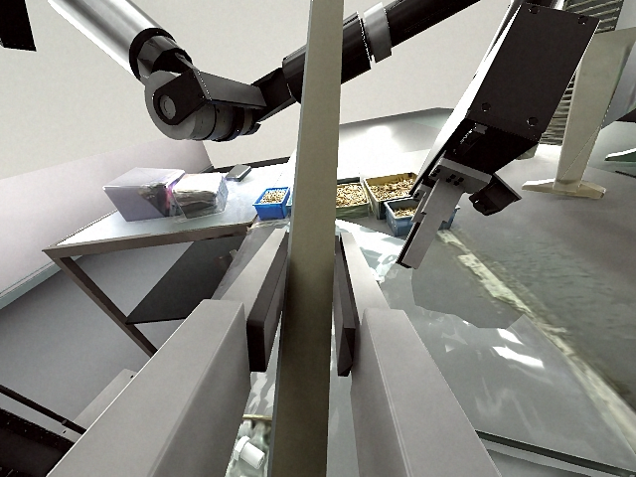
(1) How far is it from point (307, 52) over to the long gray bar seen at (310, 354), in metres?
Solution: Approximately 0.103 metres.
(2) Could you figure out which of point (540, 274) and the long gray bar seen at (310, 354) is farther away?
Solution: Point (540, 274), by depth.
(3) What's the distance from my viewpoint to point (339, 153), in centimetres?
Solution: Its depth is about 136.9 centimetres.
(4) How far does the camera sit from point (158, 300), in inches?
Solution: About 44.0 inches.
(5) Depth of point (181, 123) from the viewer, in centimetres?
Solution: Around 22.1 centimetres.
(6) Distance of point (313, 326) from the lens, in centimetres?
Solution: It's about 5.8 centimetres away.
